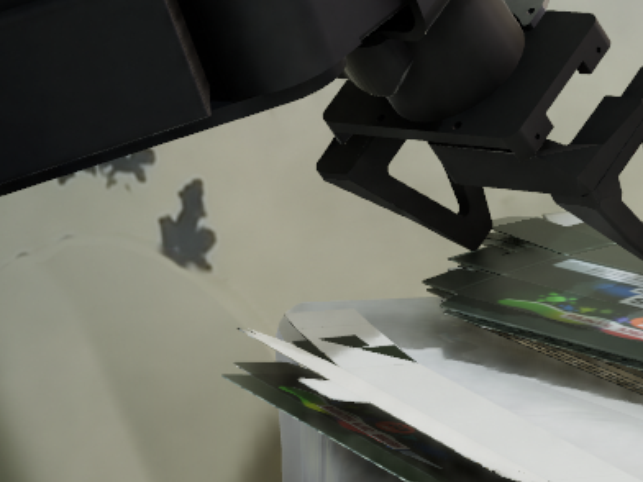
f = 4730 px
The distance separating the unfolded white box located at [442, 433] and point [58, 343] is roughly 0.3 meters.
The distance separating point [112, 102] and point [312, 128] is roughly 0.3 meters.
The camera is separated from point [200, 148] by 1.9 meters.
The unfolded white box located at [442, 433] is at a depth of 1.7 meters.
